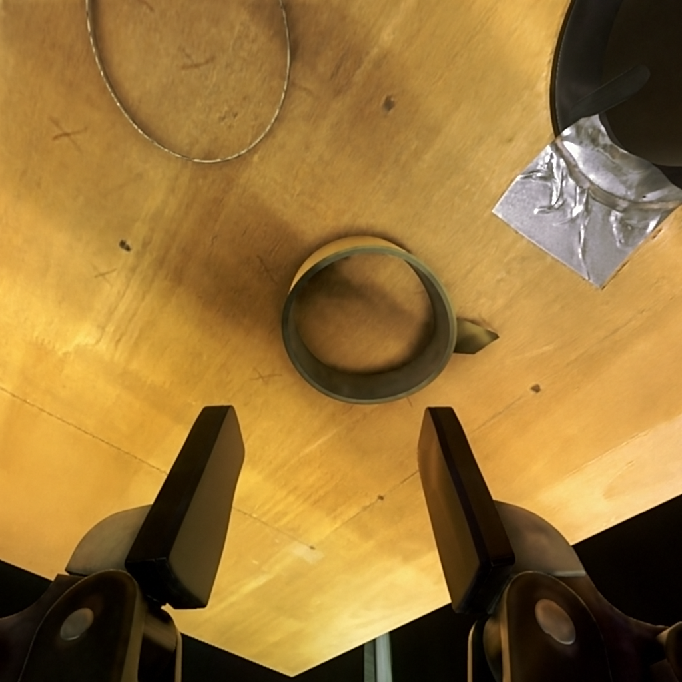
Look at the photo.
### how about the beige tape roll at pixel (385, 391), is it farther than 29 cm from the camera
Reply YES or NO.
NO

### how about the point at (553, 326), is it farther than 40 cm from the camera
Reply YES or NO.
NO

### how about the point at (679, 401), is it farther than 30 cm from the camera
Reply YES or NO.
NO

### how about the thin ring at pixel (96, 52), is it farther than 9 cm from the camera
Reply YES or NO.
YES

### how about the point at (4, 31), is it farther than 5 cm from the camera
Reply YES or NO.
YES

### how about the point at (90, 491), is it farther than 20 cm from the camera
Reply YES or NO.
YES

